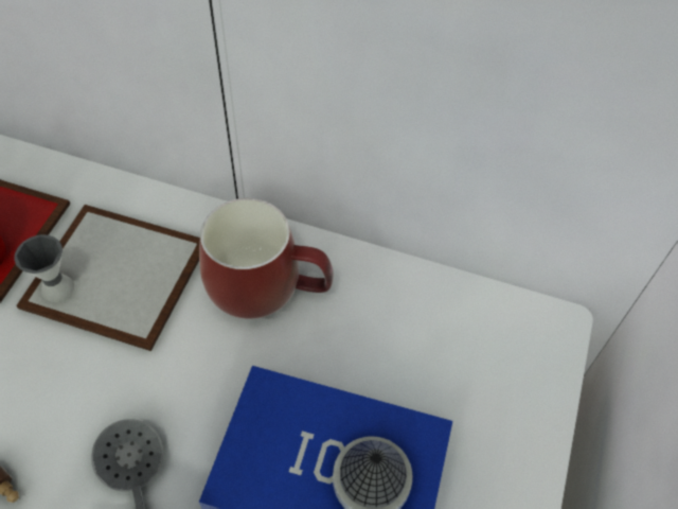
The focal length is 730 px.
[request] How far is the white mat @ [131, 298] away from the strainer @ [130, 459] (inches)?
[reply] 6.2
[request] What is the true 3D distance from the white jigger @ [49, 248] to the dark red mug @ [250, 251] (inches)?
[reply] 7.4
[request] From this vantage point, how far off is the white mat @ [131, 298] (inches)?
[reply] 27.7
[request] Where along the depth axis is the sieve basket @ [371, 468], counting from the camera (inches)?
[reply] 20.5
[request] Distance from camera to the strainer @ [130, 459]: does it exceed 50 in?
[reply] No.
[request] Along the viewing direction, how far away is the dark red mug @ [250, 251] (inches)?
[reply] 29.0
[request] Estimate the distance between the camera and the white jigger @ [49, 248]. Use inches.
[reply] 26.5
